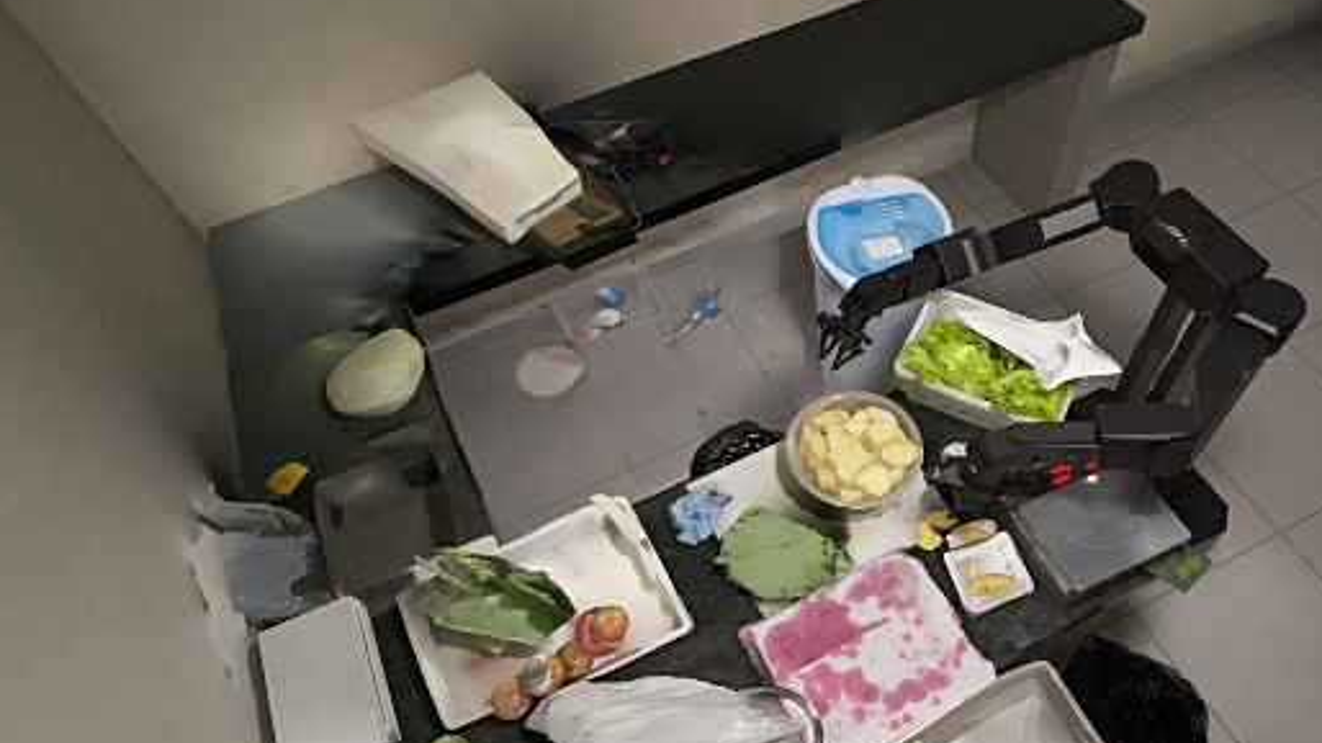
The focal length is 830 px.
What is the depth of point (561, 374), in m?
3.36
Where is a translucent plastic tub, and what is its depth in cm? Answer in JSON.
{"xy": [1004, 728], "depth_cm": 176.9}
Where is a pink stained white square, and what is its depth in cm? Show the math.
Pixel: (886, 613)
Edge pixels: (802, 694), (953, 609)
Size in pixels = √((953 − 802)² + (694 − 609)²) = 173 px
Actual size ≈ 35.9 cm
Depth = focal length × actual size / size in pixels = 830 × 35.9 / 173 = 172.2 cm
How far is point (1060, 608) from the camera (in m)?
1.74
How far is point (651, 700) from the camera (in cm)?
156.2
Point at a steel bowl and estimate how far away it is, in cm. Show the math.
Pixel: (798, 456)
Edge pixels: (784, 449), (922, 449)
Size in pixels = 922 − 784 = 138 px
Actual size ≈ 30.4 cm
Depth = focal length × actual size / size in pixels = 830 × 30.4 / 138 = 182.8 cm
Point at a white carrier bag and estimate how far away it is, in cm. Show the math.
Pixel: (716, 716)
Edge pixels: (525, 726), (809, 726)
Size in pixels = 809 − 525 = 284 px
Actual size ≈ 55.2 cm
Depth = focal length × actual size / size in pixels = 830 × 55.2 / 284 = 161.3 cm
